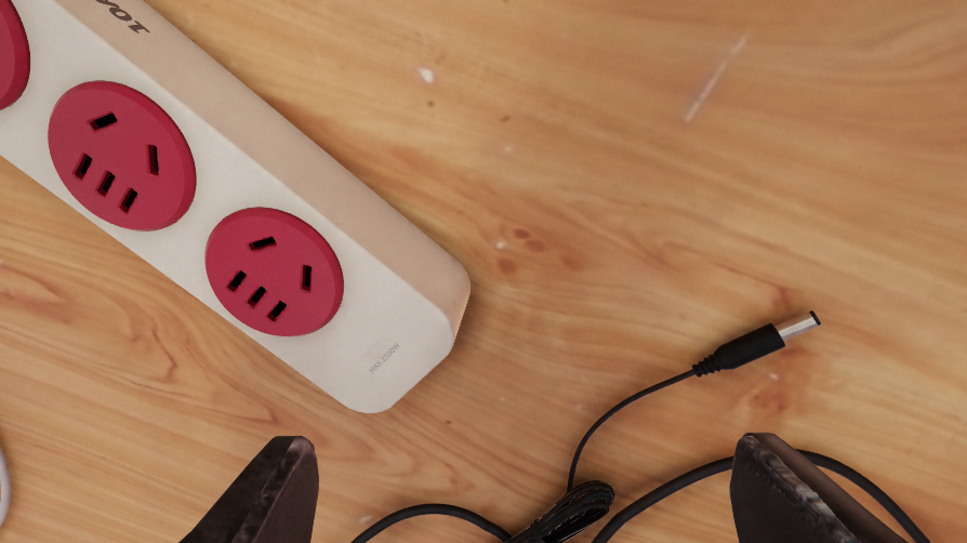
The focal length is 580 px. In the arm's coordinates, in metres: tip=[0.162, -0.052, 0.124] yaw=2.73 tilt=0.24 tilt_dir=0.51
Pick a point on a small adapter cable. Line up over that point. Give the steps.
Small adapter cable: pixel (545, 534)
Going straight down, the gripper lands at: (537, 287)
Error right in the image ≈ 0.010 m
Error up in the image ≈ -0.095 m
Image right, in the arm's axes = (cos(yaw), sin(yaw)) = (cos(2.73), sin(2.73)) = (-0.916, 0.400)
Image up, in the arm's axes = (-sin(yaw), cos(yaw)) = (-0.400, -0.916)
Move = error right × image right + error up × image up = 0.010 × (-0.916, 0.400) + (-0.095) × (-0.400, -0.916) = (0.029, 0.091) m
New position = tip + move = (0.162, -0.052) + (0.029, 0.091) = (0.191, 0.039) m
Distance to move = √(0.029² + 0.091²) = 0.096 m
Lined up before the move (within 0.02 m)? 0.096 ≥ 0.02, so no
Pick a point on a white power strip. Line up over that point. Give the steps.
White power strip: pixel (286, 215)
Going straight down, the gripper lands at: (537, 287)
Error right in the image ≈ -0.061 m
Error up in the image ≈ 0.032 m
Image right, in the arm's axes = (cos(yaw), sin(yaw)) = (cos(2.73), sin(2.73)) = (-0.916, 0.400)
Image up, in the arm's axes = (-sin(yaw), cos(yaw)) = (-0.400, -0.916)
Move = error right × image right + error up × image up = -0.061 × (-0.916, 0.400) + 0.032 × (-0.400, -0.916) = (0.043, -0.054) m
New position = tip + move = (0.162, -0.052) + (0.043, -0.054) = (0.205, -0.106) m
Distance to move = √(0.043² + (-0.054)²) = 0.069 m
Lined up before the move (within 0.02 m)? 0.069 ≥ 0.02, so no
